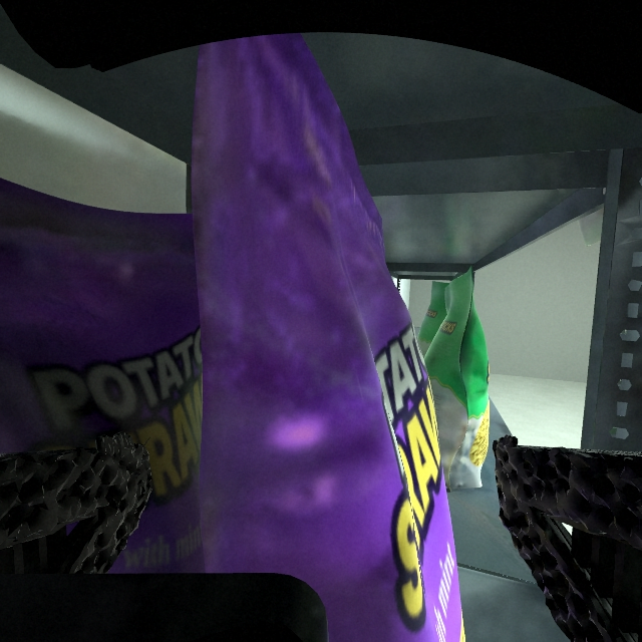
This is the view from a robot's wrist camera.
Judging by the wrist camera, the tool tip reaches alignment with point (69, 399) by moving up.
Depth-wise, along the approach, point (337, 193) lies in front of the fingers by 1.0 inches.
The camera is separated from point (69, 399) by 4.0 inches.
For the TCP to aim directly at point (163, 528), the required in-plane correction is 2.1 inches to the left and 1.3 inches down.
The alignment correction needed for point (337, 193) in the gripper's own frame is 0.2 inches to the right and 3.1 inches up.
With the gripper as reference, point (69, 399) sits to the left.
